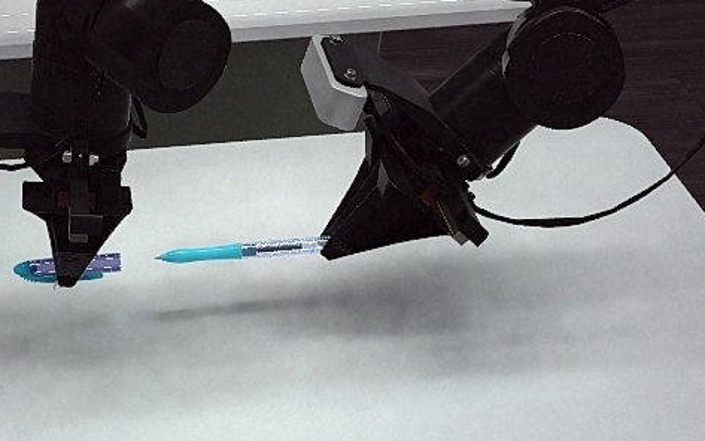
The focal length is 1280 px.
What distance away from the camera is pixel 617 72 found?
2.265 feet

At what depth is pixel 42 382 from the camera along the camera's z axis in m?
0.759

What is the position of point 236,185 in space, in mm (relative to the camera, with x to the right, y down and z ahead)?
(-87, -26, 959)

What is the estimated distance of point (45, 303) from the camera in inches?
32.58

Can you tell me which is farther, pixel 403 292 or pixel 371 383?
pixel 403 292

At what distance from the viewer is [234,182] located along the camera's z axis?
96.2cm

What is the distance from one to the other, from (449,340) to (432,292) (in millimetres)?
52

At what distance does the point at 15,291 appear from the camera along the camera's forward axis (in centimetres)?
83.8

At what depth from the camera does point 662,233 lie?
911mm

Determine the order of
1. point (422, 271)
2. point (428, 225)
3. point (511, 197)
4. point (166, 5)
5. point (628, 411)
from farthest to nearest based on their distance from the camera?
1. point (511, 197)
2. point (422, 271)
3. point (428, 225)
4. point (628, 411)
5. point (166, 5)

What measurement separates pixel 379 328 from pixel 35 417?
22.2 centimetres

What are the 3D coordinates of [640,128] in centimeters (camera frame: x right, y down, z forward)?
(54.0, -17.2, 245.6)

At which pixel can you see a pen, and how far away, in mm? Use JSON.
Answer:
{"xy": [225, 254], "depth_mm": 800}

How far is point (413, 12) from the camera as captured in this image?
3.436 feet

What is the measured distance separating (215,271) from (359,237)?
0.113 metres

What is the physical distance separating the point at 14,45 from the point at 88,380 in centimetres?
34.8

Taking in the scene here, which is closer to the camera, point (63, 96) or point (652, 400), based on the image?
point (63, 96)

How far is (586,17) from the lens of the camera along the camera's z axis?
2.243ft
